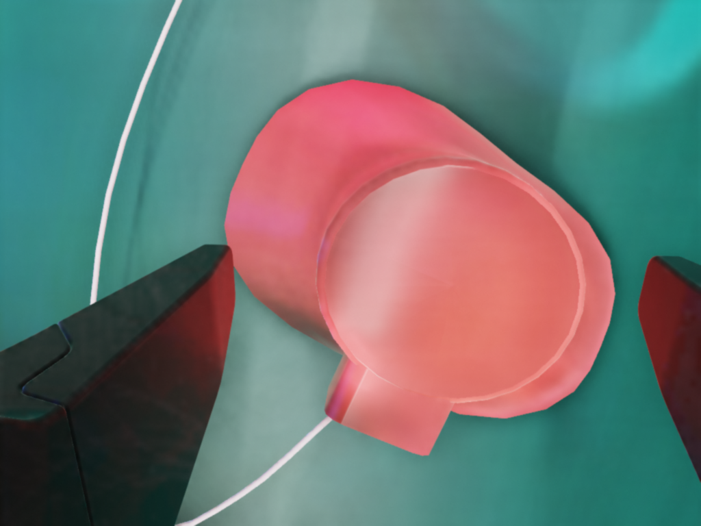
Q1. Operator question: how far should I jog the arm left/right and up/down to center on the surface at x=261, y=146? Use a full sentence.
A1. To center the surface at x=261, y=146 on the tool axis, the gripper moves 3.2 cm to the left and 0.8 cm up.

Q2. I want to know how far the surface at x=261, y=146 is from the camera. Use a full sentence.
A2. Judging by eye, the surface at x=261, y=146 is 14.5 cm from the camera.

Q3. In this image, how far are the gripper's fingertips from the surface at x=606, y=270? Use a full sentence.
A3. Measured at the fingertips, my distance to the surface at x=606, y=270 is 5.3 cm.

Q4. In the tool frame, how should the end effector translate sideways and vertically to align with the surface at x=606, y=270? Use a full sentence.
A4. It's 3.8 cm to the right and 1.5 cm down in the gripper's frame.

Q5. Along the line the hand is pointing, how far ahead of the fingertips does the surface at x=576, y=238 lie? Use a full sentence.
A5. Depth-wise, along the approach, the surface at x=576, y=238 lies in front of the fingers by 3.0 cm.

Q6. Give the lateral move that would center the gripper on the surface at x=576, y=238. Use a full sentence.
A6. Relative to the jaws, the side-to-side position of the surface at x=576, y=238 is 3.0 cm to the right.

